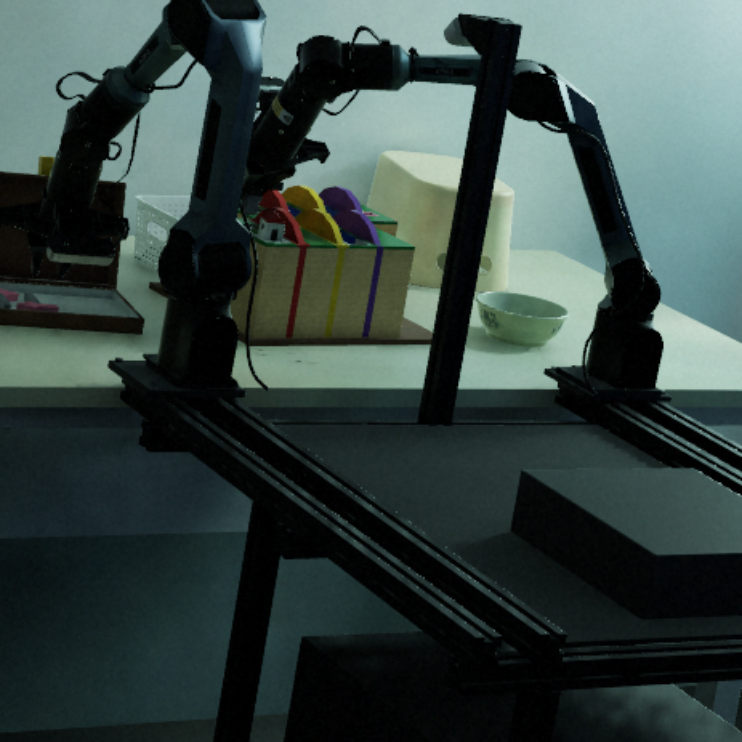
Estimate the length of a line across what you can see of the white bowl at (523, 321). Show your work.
Physical size ≈ 11.3 cm
Edge pixels: (477, 311), (560, 327)
Size in the image = sqrt((560 - 477)^2 + (327 - 311)^2) = 85 px
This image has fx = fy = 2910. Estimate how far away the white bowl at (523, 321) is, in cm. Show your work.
Depth = focal length * physical size / size in the image = 2910 * 11.3 / 85 = 386.9 cm
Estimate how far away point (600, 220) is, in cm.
361.6
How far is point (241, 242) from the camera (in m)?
3.33
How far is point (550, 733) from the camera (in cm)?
277.9
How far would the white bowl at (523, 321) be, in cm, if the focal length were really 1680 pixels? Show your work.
Depth = focal length * physical size / size in the image = 1680 * 11.3 / 85 = 223.3 cm
